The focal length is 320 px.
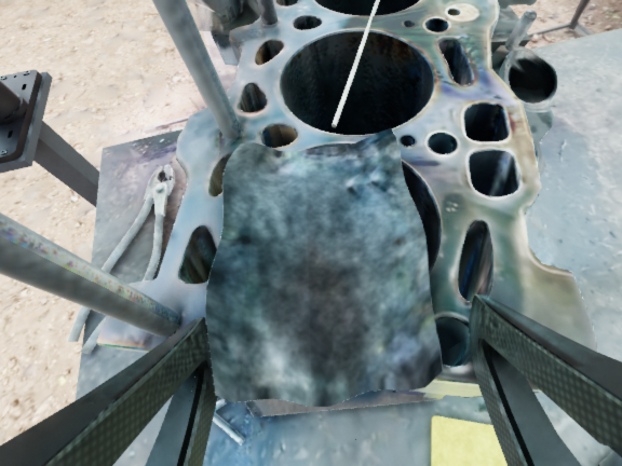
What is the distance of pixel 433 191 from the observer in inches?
4.76

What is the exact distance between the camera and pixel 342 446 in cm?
28.8

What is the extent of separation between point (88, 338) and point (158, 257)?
107mm

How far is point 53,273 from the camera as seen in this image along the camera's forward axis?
0.068m

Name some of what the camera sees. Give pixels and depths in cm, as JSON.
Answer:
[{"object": "slip joint pliers", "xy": [152, 191], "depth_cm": 44.8}, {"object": "thin whitish rod", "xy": [362, 43], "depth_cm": 16.6}]

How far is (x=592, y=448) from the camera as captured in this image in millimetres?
256

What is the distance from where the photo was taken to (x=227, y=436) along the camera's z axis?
0.306 metres

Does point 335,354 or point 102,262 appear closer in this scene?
point 335,354

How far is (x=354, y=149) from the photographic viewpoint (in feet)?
0.430

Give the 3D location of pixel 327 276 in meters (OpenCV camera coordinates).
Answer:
(0.006, 0.015, 0.109)

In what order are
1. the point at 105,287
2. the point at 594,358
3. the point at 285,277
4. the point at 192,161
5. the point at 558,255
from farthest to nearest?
the point at 558,255 > the point at 192,161 > the point at 285,277 > the point at 105,287 > the point at 594,358

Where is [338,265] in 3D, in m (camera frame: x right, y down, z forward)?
(0.010, 0.011, 0.110)

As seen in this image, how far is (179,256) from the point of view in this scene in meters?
0.123

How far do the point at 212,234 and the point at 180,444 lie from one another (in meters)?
0.067

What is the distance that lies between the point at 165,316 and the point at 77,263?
0.120 ft

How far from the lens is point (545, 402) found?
0.277 metres

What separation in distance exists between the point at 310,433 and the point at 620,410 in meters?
0.303

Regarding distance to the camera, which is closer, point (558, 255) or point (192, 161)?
point (192, 161)
